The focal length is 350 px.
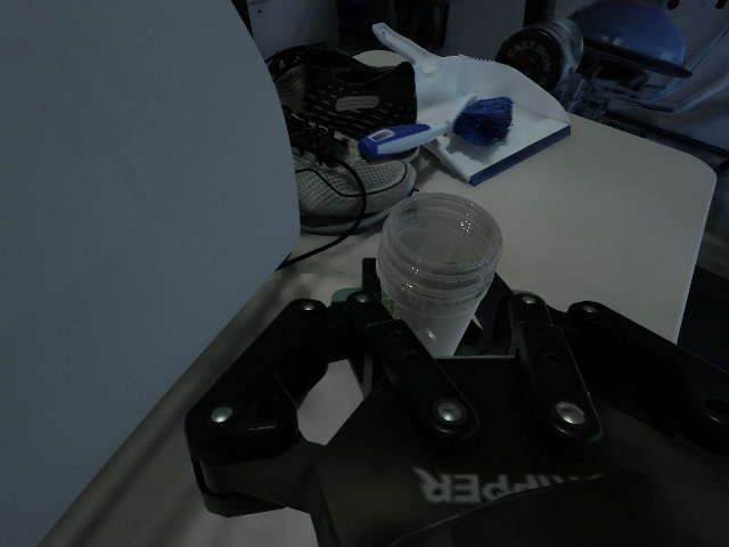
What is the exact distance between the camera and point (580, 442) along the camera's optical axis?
67 millimetres

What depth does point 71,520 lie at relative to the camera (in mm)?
196

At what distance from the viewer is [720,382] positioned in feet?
0.283

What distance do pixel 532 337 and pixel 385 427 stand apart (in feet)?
0.160

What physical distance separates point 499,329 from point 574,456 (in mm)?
69

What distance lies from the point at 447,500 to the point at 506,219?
0.365 m

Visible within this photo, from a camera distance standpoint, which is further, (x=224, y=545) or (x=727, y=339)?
(x=727, y=339)

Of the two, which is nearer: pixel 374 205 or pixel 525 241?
pixel 374 205

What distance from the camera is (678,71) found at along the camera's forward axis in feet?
4.330

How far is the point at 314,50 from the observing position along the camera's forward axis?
0.391m

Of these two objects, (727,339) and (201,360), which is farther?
(727,339)

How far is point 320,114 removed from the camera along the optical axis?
0.391 m

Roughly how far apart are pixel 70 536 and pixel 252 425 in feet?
0.710

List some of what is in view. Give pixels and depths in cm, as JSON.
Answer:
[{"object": "blue hand brush", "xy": [466, 120], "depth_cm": 41.9}]

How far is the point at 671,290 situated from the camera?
0.329 metres

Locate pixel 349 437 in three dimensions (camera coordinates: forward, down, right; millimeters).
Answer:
(74, 35, -3)

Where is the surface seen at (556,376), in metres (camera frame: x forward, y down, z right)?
(0.082, 0.024, 0.045)

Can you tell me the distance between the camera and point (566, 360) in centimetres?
8.7
